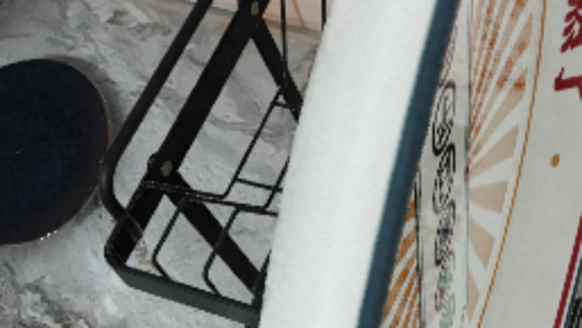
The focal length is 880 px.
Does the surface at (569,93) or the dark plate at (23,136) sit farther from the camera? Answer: Probably the dark plate at (23,136).
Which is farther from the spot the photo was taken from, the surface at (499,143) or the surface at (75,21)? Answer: The surface at (75,21) is deeper.
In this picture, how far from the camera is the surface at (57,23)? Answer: It's about 84.2 cm away.
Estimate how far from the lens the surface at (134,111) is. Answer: Close to 36.3 cm.
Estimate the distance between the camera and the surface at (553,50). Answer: It's about 20.7 cm away.
